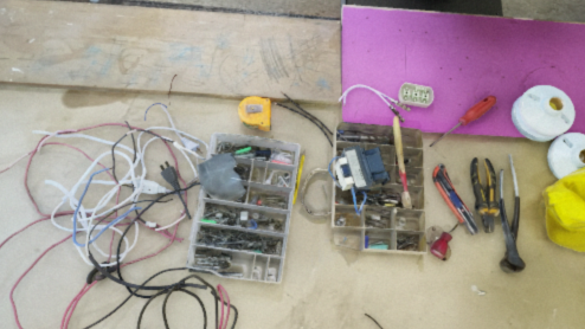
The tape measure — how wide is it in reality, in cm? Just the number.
6.7
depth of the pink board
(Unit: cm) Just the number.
94.5
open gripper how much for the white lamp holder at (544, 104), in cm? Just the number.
11.4
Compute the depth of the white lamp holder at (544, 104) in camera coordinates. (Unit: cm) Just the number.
86.3
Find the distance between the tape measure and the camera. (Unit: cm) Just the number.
86.9
